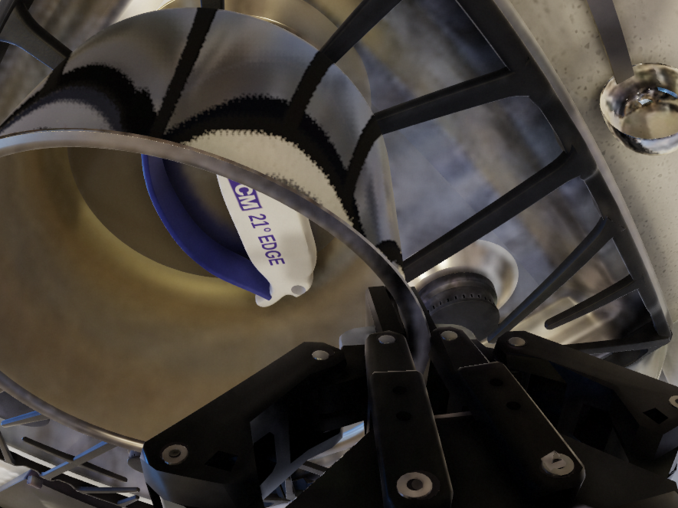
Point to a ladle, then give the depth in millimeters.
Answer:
(651, 117), 231 millimeters

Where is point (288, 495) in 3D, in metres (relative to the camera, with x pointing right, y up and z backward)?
(-0.062, -0.307, -0.555)

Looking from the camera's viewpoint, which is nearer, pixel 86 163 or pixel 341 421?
pixel 341 421

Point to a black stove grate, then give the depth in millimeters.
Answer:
(487, 87), 193 millimeters

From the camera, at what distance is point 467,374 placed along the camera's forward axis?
0.102 metres

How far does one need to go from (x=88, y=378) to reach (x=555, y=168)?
24.8cm

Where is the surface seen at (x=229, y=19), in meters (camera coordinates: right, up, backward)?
(-0.035, 0.075, -0.139)

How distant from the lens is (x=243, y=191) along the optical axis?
19.1 centimetres

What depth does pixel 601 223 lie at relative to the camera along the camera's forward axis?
0.256 m

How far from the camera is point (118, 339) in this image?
0.216 m

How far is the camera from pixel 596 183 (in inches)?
9.41

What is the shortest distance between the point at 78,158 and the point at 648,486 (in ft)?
0.773

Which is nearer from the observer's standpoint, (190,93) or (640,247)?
(190,93)

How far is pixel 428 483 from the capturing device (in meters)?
0.070

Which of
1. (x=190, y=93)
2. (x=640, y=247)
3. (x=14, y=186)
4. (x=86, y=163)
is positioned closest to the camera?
(x=190, y=93)

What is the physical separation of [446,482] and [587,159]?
20.4cm

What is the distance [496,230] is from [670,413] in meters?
0.279

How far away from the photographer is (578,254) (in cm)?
27.1

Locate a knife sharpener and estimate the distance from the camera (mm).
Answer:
(278, 237), 209 mm

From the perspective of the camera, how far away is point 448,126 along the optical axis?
0.282 meters
